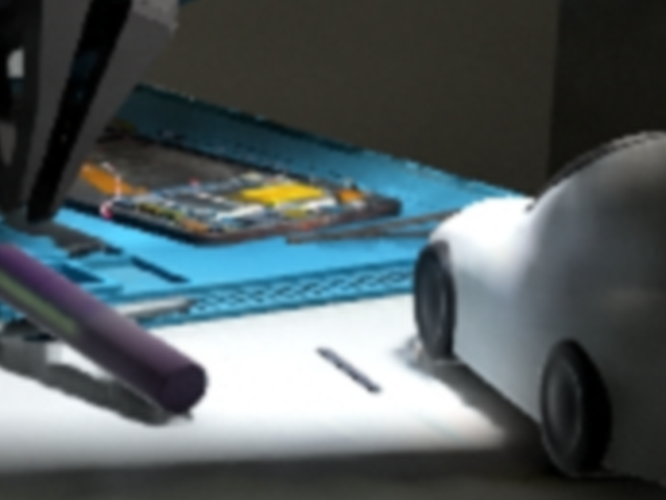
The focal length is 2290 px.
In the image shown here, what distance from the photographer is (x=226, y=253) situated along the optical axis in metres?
0.87

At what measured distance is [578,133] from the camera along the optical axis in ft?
4.16

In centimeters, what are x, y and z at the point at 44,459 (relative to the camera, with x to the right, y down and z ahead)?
(-7.9, 5.8, 63.6)

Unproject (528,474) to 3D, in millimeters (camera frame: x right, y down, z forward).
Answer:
(55, 63, 645)

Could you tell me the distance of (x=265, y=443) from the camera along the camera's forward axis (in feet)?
2.16

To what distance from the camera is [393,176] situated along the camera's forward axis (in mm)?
1038

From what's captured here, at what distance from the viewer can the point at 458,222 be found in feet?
2.43

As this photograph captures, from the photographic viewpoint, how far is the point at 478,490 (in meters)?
0.63

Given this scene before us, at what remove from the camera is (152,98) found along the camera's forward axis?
120.6 centimetres

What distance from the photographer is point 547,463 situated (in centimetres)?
65.6

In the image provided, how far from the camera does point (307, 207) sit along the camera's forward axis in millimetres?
936
